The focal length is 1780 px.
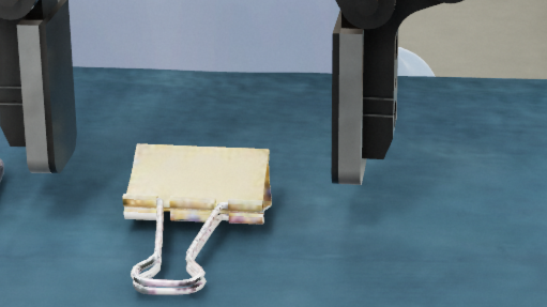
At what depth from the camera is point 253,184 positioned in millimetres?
415

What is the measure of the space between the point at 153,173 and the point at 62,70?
32mm

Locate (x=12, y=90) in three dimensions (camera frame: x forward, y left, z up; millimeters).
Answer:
(413, 60, 15)

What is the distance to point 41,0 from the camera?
40.4 centimetres

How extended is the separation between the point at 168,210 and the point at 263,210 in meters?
0.022

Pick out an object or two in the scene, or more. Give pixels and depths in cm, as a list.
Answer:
- yellow binder clip (224, 186): 41.5 cm

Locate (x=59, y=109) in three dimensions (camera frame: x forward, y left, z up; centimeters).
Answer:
(41.6, 5.0, 1.0)

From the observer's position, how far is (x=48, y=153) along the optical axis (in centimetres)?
41.3

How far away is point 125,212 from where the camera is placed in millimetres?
413

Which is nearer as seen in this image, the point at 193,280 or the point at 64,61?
the point at 193,280

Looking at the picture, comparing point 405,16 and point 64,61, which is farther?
point 64,61

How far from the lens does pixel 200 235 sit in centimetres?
39.6

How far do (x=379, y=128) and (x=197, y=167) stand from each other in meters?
0.045

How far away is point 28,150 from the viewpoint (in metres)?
0.413

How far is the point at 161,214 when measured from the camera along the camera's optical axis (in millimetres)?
404

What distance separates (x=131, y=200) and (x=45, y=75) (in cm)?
3.5

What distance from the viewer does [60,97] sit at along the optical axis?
0.417m
